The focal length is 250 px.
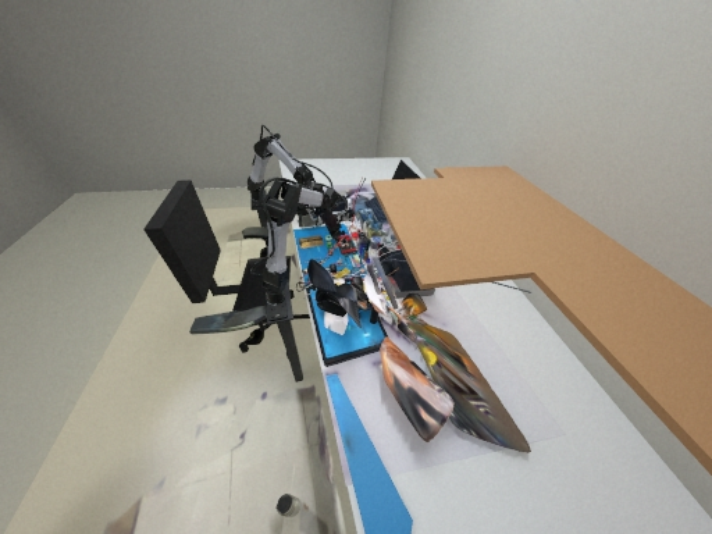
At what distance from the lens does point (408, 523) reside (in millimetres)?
591

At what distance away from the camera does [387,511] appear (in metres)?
0.605

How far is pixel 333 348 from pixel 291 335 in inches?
15.42

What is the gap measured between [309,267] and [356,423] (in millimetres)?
492

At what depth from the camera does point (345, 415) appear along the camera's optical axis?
2.451 ft

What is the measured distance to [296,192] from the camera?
811 millimetres

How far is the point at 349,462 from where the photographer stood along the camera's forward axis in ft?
2.190

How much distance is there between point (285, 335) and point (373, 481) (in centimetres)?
69.2

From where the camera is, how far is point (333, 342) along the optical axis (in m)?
0.890

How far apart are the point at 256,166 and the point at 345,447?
52.30 inches

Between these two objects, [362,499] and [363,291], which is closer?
[362,499]

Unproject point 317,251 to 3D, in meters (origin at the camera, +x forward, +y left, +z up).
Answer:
(1.269, 0.193, 0.081)

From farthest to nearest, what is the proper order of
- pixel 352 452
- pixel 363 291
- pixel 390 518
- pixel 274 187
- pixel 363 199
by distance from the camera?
pixel 363 199
pixel 363 291
pixel 274 187
pixel 352 452
pixel 390 518

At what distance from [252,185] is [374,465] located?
141.5cm

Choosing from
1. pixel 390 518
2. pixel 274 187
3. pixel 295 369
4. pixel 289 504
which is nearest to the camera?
pixel 390 518

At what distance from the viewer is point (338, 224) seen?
1144mm

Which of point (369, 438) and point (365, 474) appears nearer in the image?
point (365, 474)

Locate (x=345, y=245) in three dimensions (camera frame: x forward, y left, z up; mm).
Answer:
(1282, 53, 110)

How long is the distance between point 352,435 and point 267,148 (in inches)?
49.03

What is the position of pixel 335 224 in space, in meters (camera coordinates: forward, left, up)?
(1.151, 0.092, 0.194)

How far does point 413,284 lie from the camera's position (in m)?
1.026

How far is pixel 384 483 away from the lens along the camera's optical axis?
0.641 meters

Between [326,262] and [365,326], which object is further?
[326,262]
